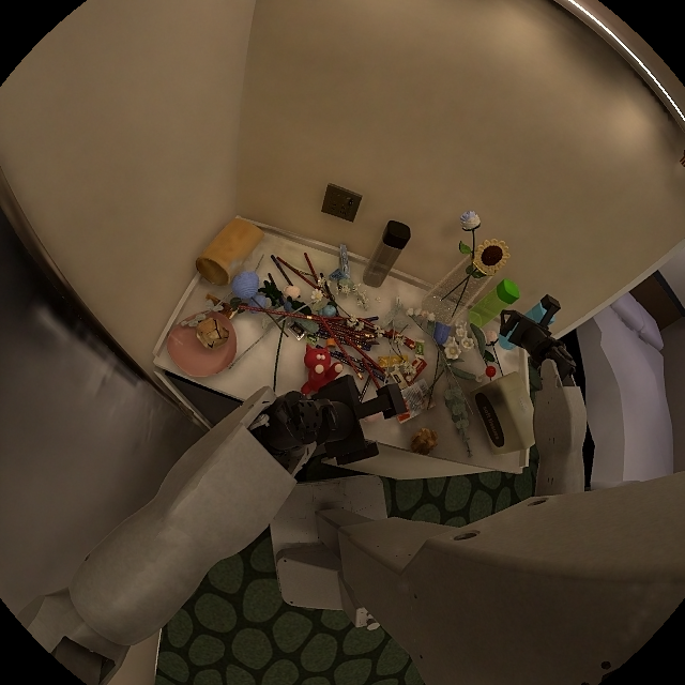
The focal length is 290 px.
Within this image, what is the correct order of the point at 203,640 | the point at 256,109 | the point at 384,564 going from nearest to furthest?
the point at 384,564
the point at 256,109
the point at 203,640

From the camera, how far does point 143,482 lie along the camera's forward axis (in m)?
0.599

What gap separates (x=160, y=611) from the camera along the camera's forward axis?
0.147m

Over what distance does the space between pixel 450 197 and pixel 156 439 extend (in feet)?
3.136

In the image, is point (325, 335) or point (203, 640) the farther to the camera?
point (203, 640)

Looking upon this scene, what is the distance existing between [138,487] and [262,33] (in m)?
1.059

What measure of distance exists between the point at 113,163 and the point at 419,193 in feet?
1.963

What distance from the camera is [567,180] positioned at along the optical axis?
43.9cm

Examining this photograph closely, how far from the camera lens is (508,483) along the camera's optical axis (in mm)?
1576

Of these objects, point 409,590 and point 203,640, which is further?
point 203,640

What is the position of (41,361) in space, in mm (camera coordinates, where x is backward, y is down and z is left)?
(-222, 23, 366)

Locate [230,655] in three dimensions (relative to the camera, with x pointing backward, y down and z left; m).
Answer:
(-0.785, 1.562, 0.558)

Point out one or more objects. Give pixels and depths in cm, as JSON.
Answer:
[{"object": "yellow sunflower", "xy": [492, 249], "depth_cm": 56.9}, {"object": "cream tissue box", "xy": [510, 410], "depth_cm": 59.7}, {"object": "red toy cat", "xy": [320, 375], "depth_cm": 56.3}, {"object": "wooden puzzle", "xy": [421, 444], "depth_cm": 58.8}, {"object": "bottle", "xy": [377, 267], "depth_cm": 72.2}]

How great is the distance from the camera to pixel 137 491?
0.563 m

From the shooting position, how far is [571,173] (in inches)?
16.67

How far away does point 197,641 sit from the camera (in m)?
0.778

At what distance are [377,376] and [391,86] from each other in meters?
0.623

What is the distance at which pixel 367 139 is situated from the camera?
514 millimetres
